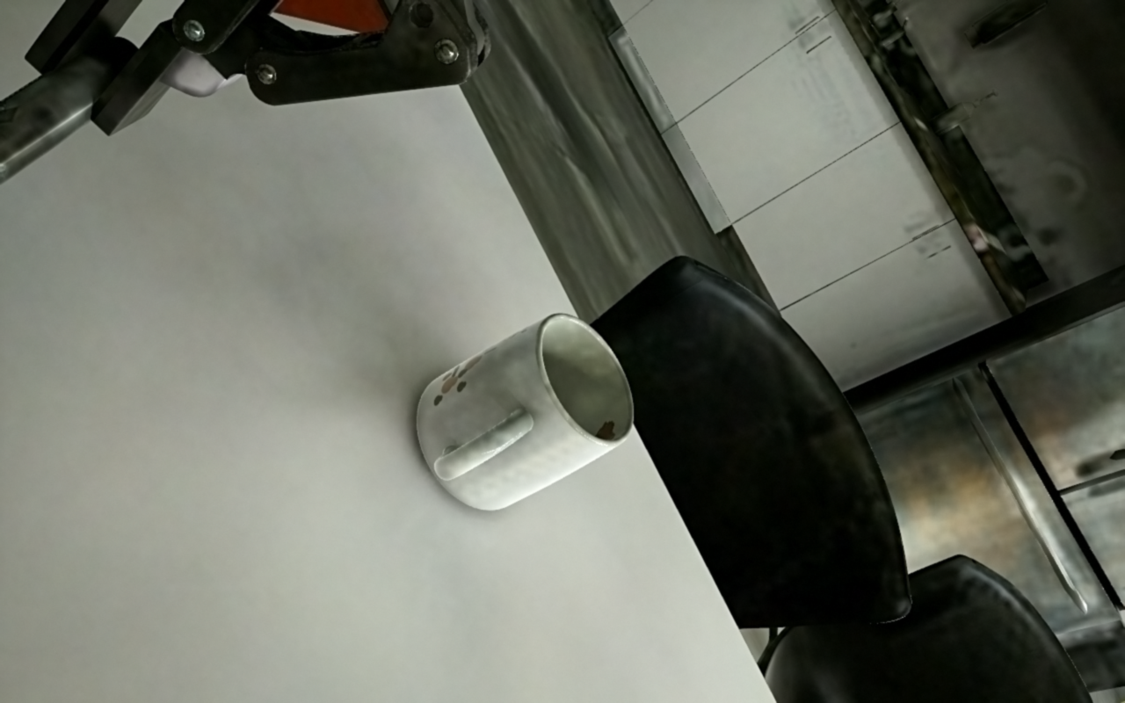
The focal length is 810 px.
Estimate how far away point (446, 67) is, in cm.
19.9
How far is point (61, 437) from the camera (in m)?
0.345
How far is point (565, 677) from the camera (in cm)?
50.9
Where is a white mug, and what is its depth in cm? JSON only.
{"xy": [494, 453], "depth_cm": 42.4}
